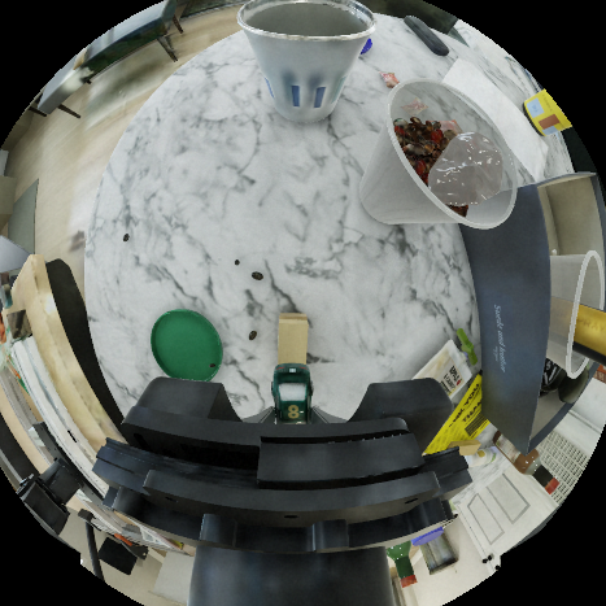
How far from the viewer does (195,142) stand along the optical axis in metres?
0.185

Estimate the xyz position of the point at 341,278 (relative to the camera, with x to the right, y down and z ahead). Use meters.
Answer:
(0.037, -0.024, 0.217)

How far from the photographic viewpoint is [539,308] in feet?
0.390

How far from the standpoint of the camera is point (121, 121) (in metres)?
0.747

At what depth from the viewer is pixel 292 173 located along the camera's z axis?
0.649ft

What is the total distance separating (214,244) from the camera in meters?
0.207

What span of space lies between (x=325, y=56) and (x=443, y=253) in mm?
217

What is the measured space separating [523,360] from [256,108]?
377mm

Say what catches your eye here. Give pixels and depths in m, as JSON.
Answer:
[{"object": "green lid", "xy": [171, 344], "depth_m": 0.218}, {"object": "tumbler", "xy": [309, 88], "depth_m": 0.126}, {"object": "translucent plastic cup", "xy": [400, 183], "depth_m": 0.108}, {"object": "dark green toy car", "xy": [292, 391], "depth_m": 0.137}, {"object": "wooden block", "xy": [290, 338], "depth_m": 0.193}]

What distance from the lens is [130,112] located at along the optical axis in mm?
741

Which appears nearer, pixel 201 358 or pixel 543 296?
pixel 543 296

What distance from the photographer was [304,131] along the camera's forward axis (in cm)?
19.0

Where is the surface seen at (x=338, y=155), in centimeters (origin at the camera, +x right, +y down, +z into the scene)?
(3.6, -14.8, 19.6)

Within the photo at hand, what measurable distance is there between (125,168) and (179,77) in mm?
145

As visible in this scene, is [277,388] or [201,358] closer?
[277,388]

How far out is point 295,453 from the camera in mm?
33

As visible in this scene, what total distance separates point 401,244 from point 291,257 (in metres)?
0.112

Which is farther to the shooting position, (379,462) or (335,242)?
(335,242)
